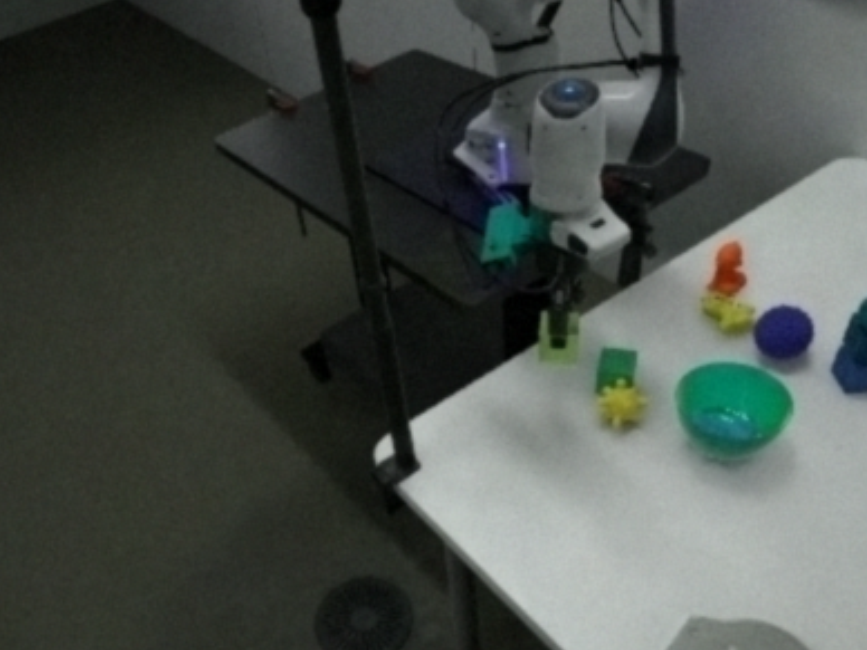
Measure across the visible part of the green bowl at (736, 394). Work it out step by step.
Physical size ≈ 15.6 cm
Opposite edges: (677, 410), (792, 410)
Size in the image = 792 - 677 = 115 px
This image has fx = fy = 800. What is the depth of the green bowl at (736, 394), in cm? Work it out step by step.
Depth = focal length × physical size / size in the image = 800 × 15.6 / 115 = 108.5 cm
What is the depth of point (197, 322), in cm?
256.3
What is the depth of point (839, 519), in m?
1.043
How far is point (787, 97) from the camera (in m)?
1.665
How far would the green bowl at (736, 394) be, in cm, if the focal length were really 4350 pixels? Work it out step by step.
Depth = focal length × physical size / size in the image = 4350 × 15.6 / 115 = 590.1 cm
